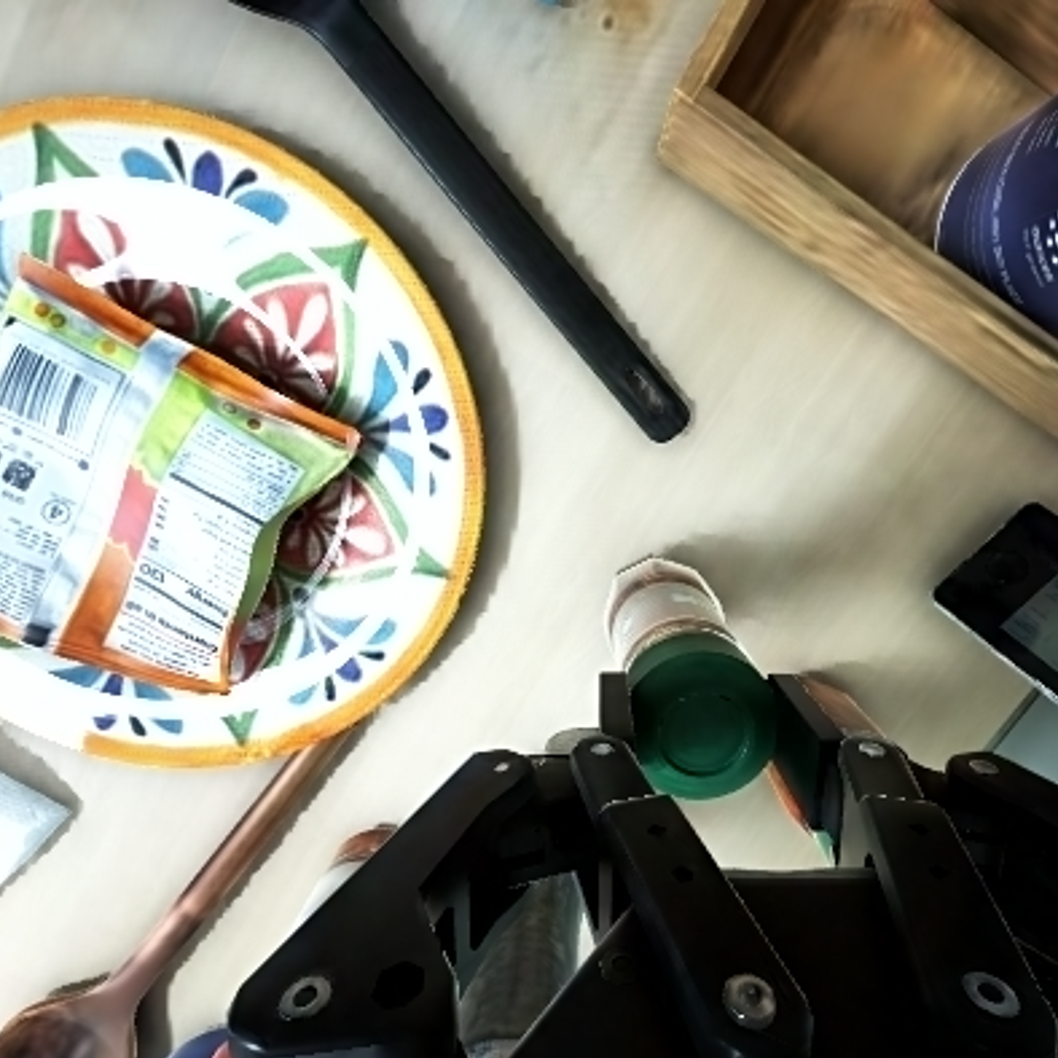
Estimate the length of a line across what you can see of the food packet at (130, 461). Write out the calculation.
Actual size ≈ 13.3 cm
Edges: (32, 647), (193, 345)
Apparent size = √((193 − 32)² + (647 − 345)²) = 342 px
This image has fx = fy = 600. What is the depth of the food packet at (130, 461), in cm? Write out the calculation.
Distance from the camera = focal length × actual size ÷ apparent size = 600 × 13.3 ÷ 342 = 23.3 cm
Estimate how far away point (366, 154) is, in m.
0.236
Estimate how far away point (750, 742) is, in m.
0.150
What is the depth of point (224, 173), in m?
0.221
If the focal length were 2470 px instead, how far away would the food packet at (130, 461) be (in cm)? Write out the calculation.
Distance from the camera = focal length × actual size ÷ apparent size = 2470 × 13.3 ÷ 342 = 96.1 cm
